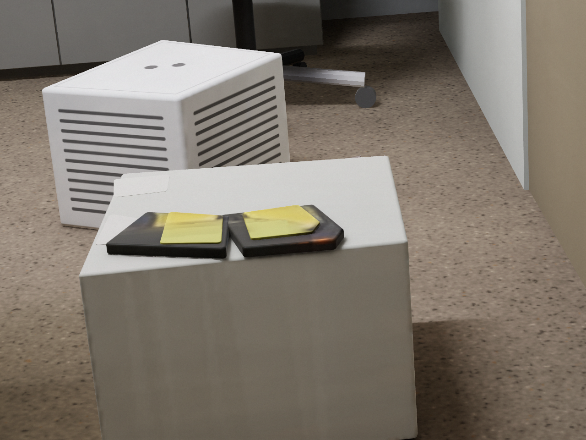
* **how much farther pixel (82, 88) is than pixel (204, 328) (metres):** 0.93
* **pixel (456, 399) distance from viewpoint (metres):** 2.19
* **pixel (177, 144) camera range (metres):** 2.84
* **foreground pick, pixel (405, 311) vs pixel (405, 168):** pixel (405, 311)
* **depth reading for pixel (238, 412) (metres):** 2.05
